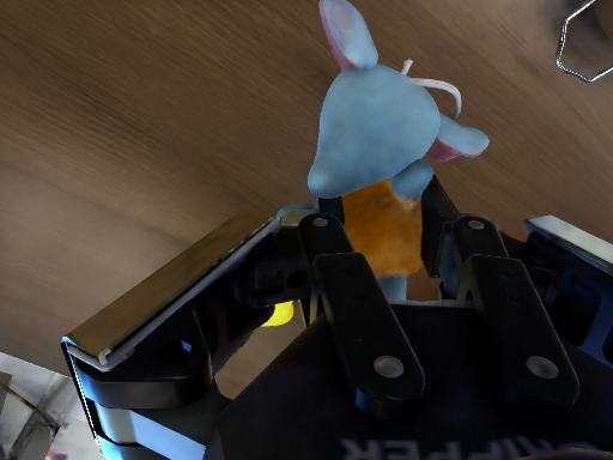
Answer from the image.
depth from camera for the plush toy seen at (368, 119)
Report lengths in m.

0.14 meters

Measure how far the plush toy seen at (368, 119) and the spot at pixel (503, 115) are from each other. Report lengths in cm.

14 centimeters

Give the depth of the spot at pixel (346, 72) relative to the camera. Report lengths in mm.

146 millimeters

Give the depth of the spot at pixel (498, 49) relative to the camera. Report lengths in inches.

9 inches

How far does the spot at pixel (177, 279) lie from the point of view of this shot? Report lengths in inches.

4 inches

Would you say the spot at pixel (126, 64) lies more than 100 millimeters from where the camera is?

Yes

